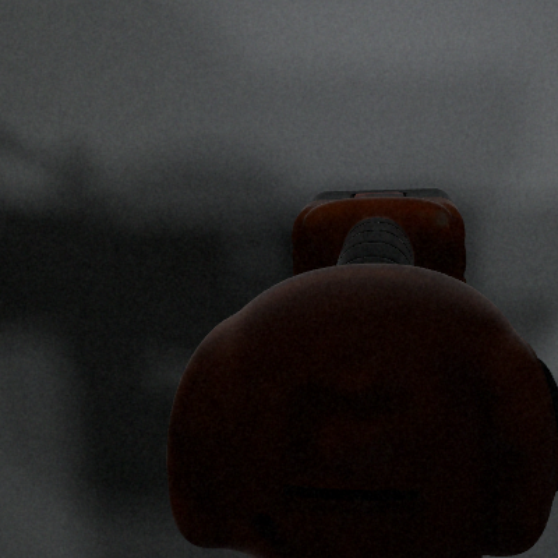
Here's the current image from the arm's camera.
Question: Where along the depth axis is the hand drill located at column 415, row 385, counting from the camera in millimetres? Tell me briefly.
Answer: 122 mm or so.

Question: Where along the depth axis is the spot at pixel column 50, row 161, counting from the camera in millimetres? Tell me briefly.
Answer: 383 mm or so.

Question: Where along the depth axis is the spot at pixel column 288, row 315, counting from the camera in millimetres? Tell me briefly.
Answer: 138 mm or so.

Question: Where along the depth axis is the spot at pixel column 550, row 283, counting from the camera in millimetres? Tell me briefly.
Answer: 356 mm or so.

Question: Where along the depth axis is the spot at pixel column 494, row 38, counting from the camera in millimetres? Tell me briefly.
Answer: 333 mm or so.

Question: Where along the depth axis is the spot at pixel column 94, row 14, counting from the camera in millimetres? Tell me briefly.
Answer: 362 mm or so.

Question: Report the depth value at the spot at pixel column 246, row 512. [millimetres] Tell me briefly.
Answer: Maybe 129 mm.

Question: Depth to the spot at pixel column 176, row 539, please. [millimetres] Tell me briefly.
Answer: Approximately 422 mm.

